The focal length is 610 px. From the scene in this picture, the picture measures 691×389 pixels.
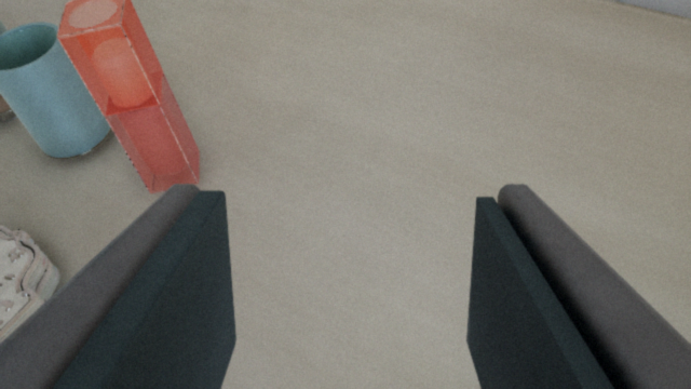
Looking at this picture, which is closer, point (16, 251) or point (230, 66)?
point (16, 251)

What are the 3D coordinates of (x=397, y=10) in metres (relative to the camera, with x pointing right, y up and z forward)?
(0.026, 0.091, 0.301)

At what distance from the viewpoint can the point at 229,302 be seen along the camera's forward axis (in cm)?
7.6

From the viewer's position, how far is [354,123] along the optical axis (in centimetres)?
25.3

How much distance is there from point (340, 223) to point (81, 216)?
0.104m

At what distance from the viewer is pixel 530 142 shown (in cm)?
23.3

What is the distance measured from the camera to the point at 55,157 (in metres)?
0.261

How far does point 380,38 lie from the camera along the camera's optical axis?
28.8 cm

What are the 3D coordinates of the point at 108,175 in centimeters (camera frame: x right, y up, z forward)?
(-9.9, 0.8, 25.3)

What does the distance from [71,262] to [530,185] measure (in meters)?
0.171

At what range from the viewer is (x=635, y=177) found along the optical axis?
0.215 meters

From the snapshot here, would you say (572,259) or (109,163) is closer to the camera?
(572,259)

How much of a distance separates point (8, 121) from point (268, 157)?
0.134 meters

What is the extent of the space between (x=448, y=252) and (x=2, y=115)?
0.711ft

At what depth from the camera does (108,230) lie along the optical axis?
0.766 ft

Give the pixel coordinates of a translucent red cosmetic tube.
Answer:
[108, 40]

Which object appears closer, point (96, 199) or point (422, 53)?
point (96, 199)

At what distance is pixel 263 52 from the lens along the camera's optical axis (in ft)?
0.964
